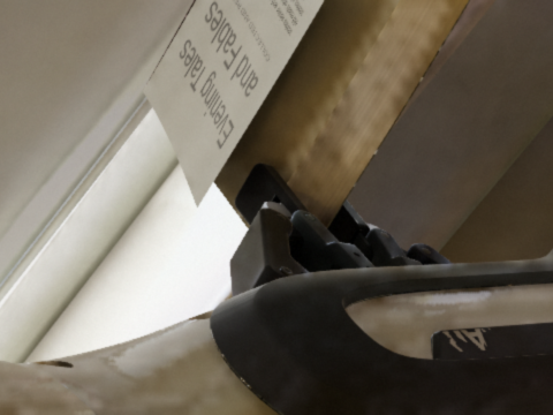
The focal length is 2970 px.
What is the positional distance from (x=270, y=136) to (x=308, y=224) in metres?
0.062

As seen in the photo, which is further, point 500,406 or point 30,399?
point 500,406

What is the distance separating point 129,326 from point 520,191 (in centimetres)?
25.2

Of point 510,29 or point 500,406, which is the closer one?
point 500,406

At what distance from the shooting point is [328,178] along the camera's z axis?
1.173m

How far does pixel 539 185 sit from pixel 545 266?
0.867m

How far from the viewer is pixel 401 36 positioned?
1.152 meters

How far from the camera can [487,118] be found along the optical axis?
5.319ft

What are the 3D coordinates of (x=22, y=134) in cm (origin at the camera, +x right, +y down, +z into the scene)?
(-12.4, -3.6, 144.4)

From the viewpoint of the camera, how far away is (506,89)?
161.1 centimetres

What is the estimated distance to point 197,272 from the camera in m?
1.591

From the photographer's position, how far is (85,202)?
160.0 cm

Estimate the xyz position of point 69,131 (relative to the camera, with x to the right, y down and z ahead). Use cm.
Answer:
(-10.2, -3.7, 145.9)

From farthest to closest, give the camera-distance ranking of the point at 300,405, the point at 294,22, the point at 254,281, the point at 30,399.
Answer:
1. the point at 294,22
2. the point at 254,281
3. the point at 300,405
4. the point at 30,399

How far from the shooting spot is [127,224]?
1.630 m

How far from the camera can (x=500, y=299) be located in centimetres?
82.4

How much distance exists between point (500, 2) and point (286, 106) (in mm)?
394

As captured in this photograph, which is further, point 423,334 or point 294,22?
point 294,22

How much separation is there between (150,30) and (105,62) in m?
0.027

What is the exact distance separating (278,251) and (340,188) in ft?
0.281

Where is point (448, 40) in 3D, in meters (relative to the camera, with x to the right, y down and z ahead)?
(0.088, -0.085, 1.510)

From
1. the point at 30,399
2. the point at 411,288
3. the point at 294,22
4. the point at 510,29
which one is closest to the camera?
the point at 30,399

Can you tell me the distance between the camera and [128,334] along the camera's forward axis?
5.312ft
